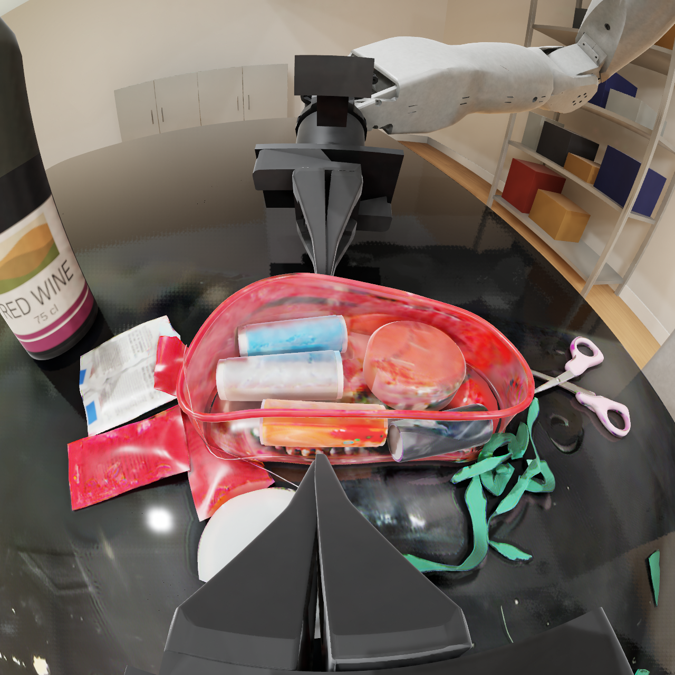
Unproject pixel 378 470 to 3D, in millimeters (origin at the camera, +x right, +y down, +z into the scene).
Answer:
(19, 61, 143)

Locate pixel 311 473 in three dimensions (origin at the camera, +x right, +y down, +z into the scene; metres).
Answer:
(-0.008, 0.040, 0.093)

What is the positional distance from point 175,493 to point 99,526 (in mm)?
45

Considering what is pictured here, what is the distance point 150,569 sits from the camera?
0.10 metres

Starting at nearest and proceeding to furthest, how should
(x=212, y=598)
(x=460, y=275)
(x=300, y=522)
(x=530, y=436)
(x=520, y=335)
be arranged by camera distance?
(x=212, y=598), (x=300, y=522), (x=530, y=436), (x=520, y=335), (x=460, y=275)

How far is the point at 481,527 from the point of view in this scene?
12.0cm

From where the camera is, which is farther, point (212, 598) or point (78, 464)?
point (78, 464)

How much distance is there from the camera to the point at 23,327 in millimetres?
142

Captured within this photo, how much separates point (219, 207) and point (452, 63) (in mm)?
288

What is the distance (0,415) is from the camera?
0.13 meters

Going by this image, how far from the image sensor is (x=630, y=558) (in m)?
0.10

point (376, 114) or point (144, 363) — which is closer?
point (144, 363)

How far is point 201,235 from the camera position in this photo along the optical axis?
27.8cm

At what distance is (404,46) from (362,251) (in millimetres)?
237

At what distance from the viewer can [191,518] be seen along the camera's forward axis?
11.9 cm

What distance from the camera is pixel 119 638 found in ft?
0.24

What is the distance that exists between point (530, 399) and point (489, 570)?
0.257 feet
